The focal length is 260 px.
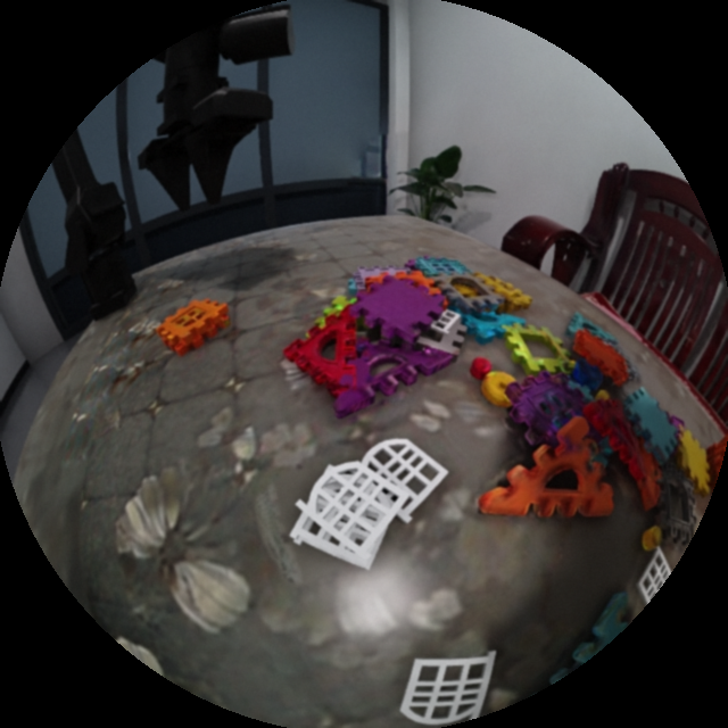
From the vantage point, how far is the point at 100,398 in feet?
0.390

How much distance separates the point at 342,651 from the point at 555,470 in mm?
103

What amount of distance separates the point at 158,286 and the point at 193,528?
345 mm

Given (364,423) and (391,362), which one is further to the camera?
(391,362)

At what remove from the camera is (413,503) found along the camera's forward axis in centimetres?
8.5

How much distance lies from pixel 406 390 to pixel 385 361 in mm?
23

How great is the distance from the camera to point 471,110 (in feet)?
3.016

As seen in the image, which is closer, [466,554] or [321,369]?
[466,554]

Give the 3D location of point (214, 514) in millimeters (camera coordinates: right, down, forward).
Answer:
(-61, 62, 80)

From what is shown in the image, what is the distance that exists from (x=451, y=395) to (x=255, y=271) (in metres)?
0.253

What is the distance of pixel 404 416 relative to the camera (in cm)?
12.0

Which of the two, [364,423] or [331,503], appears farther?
[364,423]

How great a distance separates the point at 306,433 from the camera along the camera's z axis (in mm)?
113

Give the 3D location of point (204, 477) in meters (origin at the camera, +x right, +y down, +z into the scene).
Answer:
(-0.072, 0.051, 0.092)

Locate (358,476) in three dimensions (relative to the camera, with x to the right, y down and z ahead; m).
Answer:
(-0.002, 0.042, 0.089)

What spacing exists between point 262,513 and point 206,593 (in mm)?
43

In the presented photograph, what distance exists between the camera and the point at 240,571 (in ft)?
0.211

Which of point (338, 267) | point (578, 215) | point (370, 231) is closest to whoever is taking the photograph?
point (338, 267)

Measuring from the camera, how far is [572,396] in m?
0.111

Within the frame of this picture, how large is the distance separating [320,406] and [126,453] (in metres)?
0.119

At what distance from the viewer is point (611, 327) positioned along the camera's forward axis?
0.195 metres

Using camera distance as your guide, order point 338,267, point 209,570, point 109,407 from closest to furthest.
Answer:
point 209,570 < point 109,407 < point 338,267

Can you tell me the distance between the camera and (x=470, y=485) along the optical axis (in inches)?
3.64
